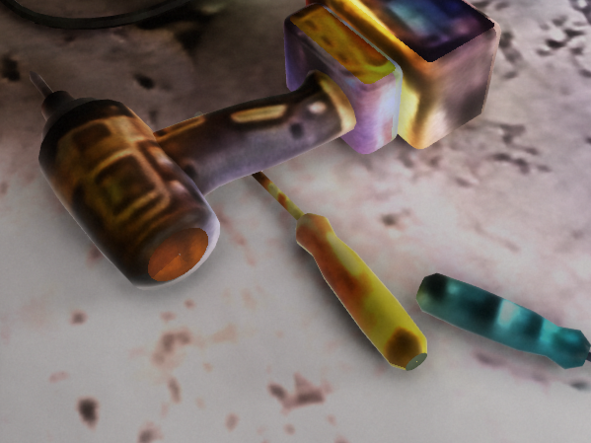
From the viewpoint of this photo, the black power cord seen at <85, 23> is twenty-two inches away.
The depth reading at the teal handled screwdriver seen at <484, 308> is sixteen inches.
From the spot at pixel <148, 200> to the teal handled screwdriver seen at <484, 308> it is seven inches.
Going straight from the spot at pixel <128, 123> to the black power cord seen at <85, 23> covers six inches.
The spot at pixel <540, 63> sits twenty-one inches from the camera.
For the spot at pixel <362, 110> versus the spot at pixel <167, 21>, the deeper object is the spot at pixel <167, 21>.
